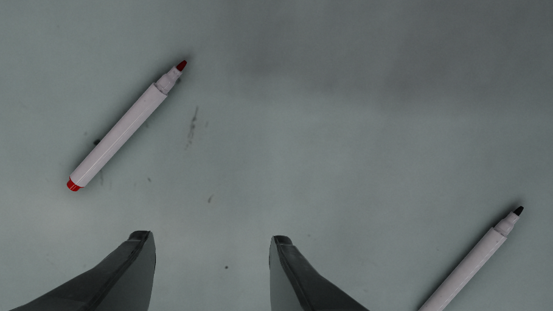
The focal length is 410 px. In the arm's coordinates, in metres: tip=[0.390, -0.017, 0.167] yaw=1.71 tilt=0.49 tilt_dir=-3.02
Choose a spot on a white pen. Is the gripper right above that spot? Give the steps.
White pen: at (473, 264)
Going straight down, the gripper lands at: (221, 154)
Gap right in the image ≈ 0.144 m
Gap up in the image ≈ -0.056 m
Image right, in the arm's axes = (cos(yaw), sin(yaw)) = (cos(1.71), sin(1.71)) = (-0.139, 0.990)
Image up, in the arm's axes = (-sin(yaw), cos(yaw)) = (-0.990, -0.139)
Move = gap right · image right + gap up · image up = 0.144 · (-0.139, 0.990) + (-0.056) · (-0.990, -0.139) = (0.035, 0.150) m
Goal = tip + move = (0.390, -0.017) + (0.035, 0.150) = (0.425, 0.133) m
Length of the move = √(0.035² + 0.150²) = 0.154 m
Lined up (within 0.02 m)? 0.154 ≥ 0.02, so no
